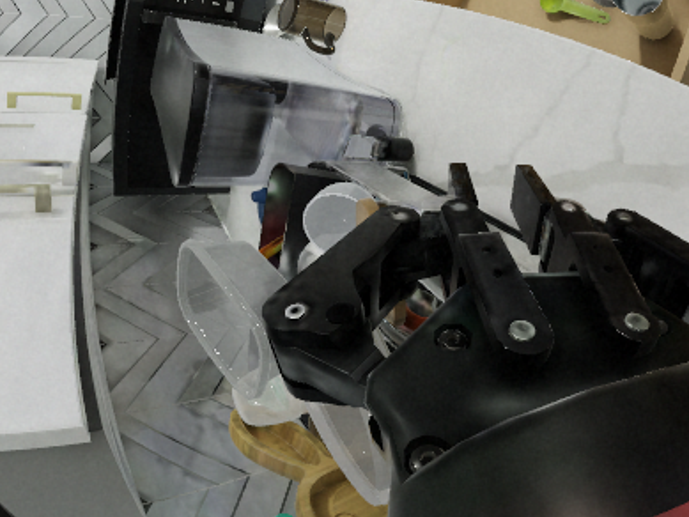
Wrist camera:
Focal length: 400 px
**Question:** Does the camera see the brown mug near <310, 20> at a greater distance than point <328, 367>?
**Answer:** yes

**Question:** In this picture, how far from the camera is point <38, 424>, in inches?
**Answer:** 7.2 in

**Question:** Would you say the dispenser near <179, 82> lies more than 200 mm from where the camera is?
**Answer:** yes

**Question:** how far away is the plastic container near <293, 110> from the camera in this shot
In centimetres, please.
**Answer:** 38.0 cm

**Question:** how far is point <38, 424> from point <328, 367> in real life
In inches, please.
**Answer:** 8.9 in

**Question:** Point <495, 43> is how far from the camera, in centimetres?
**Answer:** 34.6 cm

